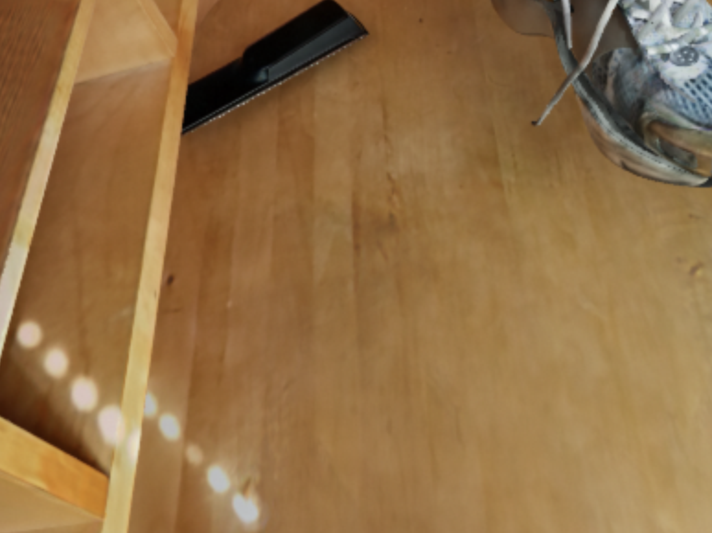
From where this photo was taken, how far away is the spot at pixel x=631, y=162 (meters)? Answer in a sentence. I'd say 0.392 meters.
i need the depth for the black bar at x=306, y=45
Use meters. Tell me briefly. 0.634 meters, roughly.
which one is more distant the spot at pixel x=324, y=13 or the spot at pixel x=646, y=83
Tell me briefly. The spot at pixel x=324, y=13, by depth.
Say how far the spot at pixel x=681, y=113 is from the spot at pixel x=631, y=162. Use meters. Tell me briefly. Somewhere around 0.038 meters.
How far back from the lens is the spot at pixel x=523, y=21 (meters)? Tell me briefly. Around 0.477 meters.
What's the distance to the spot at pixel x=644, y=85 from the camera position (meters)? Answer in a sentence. The camera is 0.380 meters from the spot at pixel x=644, y=85.
